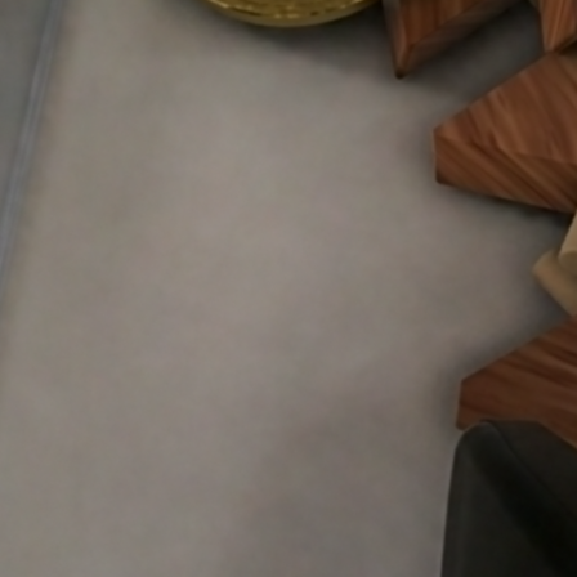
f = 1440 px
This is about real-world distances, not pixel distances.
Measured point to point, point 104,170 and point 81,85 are 0.012 m apart.
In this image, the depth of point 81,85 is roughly 0.186 m.
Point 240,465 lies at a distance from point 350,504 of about 0.014 m.
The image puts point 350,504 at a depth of 0.170 m.
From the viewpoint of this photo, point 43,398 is 0.171 m away.
